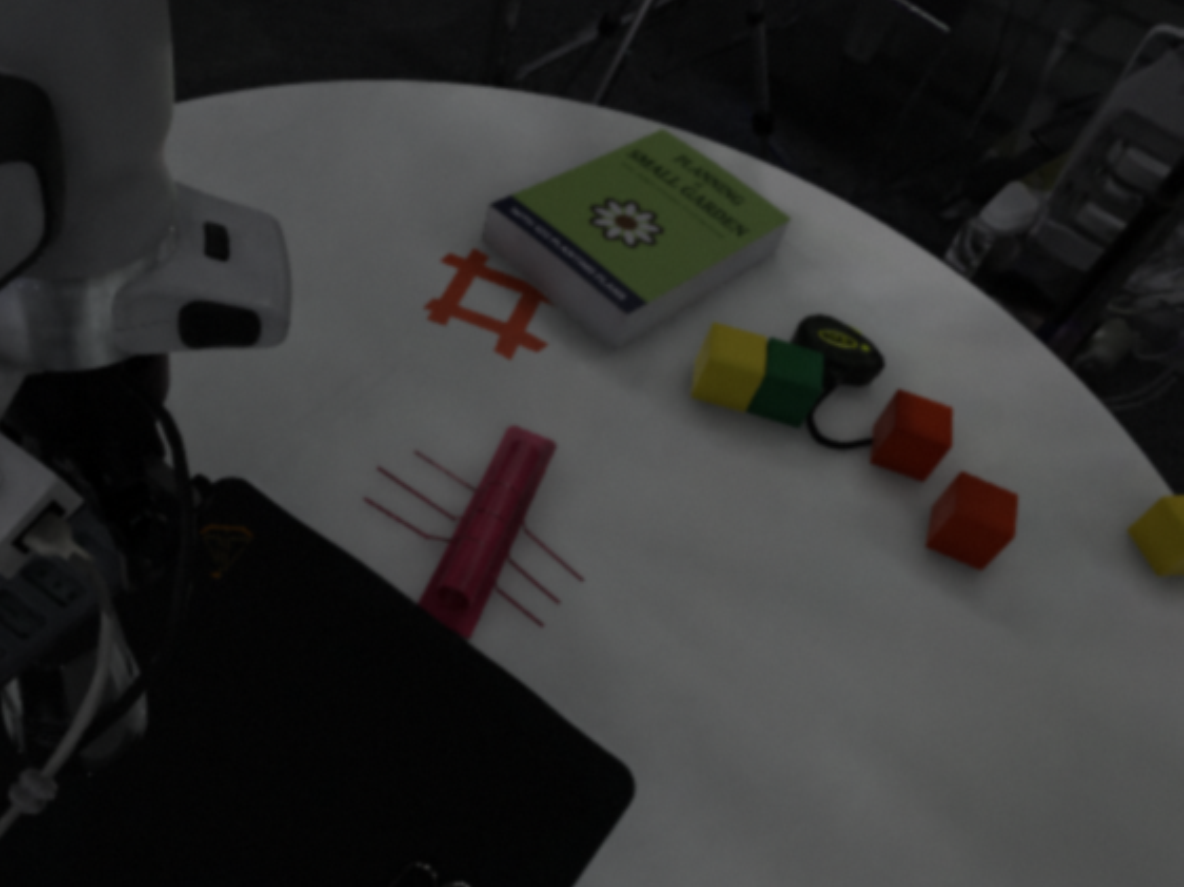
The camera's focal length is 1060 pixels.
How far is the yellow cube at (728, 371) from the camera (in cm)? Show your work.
Physical size ~ 6.9 cm
Edge pixels: (719, 406), (740, 328)
Size in pixels = sqrt((740 - 719)**2 + (406 - 328)**2) = 81 px
Distance from the camera = focal length * physical size / size in pixels = 1060 * 6.9 / 81 = 90.3 cm
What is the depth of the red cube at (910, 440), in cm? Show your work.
Physical size ~ 6.8 cm
Edge pixels: (900, 473), (925, 398)
Size in pixels = sqrt((925 - 900)**2 + (473 - 398)**2) = 79 px
Distance from the camera = focal length * physical size / size in pixels = 1060 * 6.8 / 79 = 91.2 cm
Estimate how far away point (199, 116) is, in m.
1.05
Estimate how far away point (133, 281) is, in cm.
38.6
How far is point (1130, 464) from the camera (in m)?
0.99
